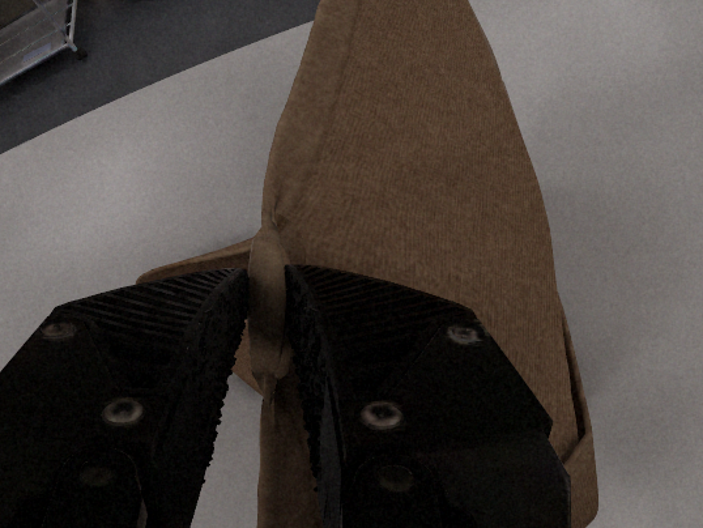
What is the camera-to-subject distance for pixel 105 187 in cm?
45.3

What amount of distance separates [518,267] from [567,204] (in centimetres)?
20.7

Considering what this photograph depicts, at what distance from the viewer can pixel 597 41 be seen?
1.299ft

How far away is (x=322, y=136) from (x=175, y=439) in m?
0.12

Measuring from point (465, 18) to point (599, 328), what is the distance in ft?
0.75

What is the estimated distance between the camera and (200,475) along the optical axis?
3.11 inches

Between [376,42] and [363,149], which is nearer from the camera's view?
[363,149]

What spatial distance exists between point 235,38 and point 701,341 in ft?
5.06

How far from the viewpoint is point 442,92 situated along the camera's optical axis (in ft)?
0.66

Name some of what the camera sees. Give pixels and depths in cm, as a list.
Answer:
- rack (50, 18): 145.1 cm

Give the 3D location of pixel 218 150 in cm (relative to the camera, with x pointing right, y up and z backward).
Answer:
(-11.6, 9.8, -43.8)

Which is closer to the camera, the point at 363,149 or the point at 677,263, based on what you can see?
the point at 363,149

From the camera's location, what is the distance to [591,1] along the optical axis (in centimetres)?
40.7

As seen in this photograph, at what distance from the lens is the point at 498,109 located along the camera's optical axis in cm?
21.8

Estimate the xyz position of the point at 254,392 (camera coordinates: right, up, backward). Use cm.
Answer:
(-6.9, -9.6, -37.4)

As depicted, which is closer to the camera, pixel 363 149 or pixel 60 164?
pixel 363 149

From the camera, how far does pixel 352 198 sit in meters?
0.16

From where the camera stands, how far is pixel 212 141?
1.451 feet
